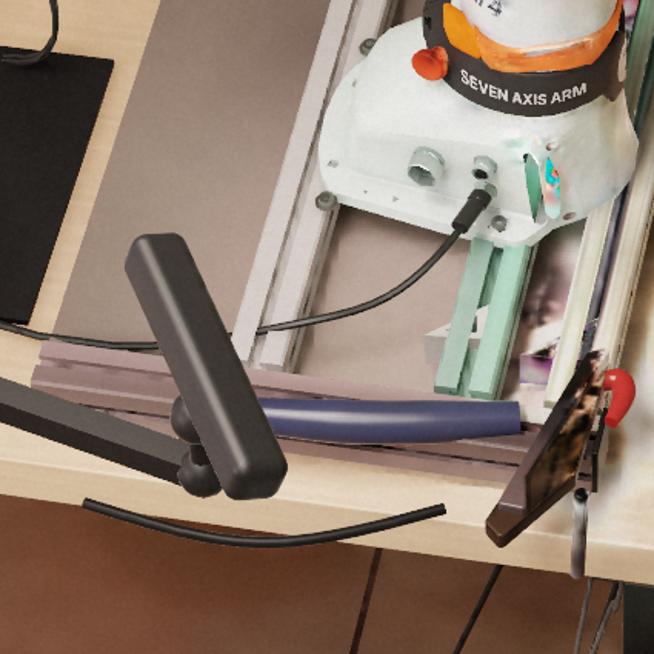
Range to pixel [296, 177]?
3.48 m

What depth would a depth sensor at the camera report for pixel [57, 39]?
3.65 m

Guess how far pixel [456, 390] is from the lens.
3.35 m

